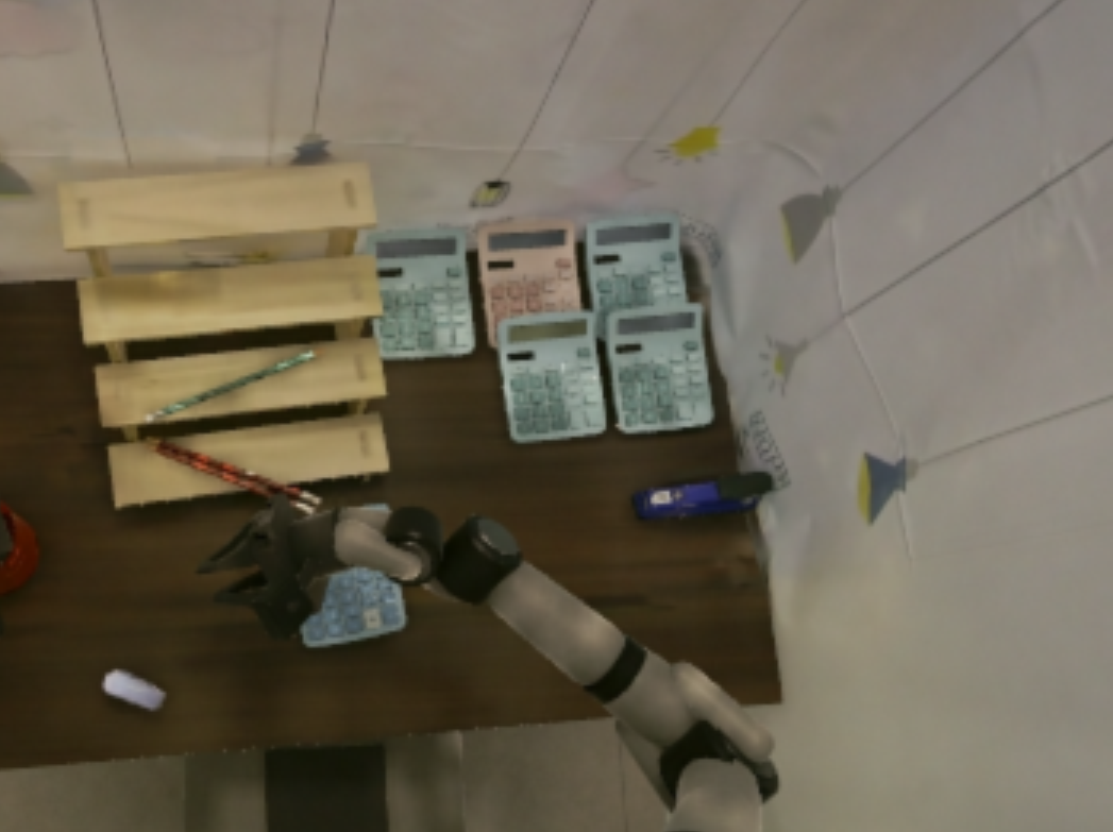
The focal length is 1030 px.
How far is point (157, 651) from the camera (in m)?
1.177
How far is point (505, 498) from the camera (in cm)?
125.7
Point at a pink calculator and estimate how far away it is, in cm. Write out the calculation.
Location: (527, 272)
Edge pixels: (482, 288), (576, 278)
Span in pixels = sqrt((576 - 482)^2 + (288 - 278)^2) = 95 px
Real span ≈ 12.2 cm
Depth = focal length * real span / span in pixels = 1030 * 12.2 / 95 = 132.3 cm
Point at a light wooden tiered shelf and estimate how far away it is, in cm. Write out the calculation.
Location: (164, 202)
Edge pixels: (97, 344), (363, 325)
Span in pixels = sqrt((363 - 97)^2 + (344 - 325)^2) = 267 px
Real span ≈ 27.6 cm
Depth = focal length * real span / span in pixels = 1030 * 27.6 / 267 = 106.5 cm
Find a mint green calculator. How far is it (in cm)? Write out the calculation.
Location: (661, 349)
Edge pixels: (650, 306), (665, 429)
Span in pixels = sqrt((665 - 650)^2 + (429 - 306)^2) = 124 px
Real span ≈ 15.5 cm
Depth = focal length * real span / span in pixels = 1030 * 15.5 / 124 = 128.8 cm
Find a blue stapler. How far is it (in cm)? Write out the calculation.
Location: (712, 498)
Edge pixels: (635, 512), (774, 486)
Span in pixels = sqrt((774 - 635)^2 + (512 - 486)^2) = 141 px
Real span ≈ 16.6 cm
Depth = focal length * real span / span in pixels = 1030 * 16.6 / 141 = 121.3 cm
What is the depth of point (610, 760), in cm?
197.3
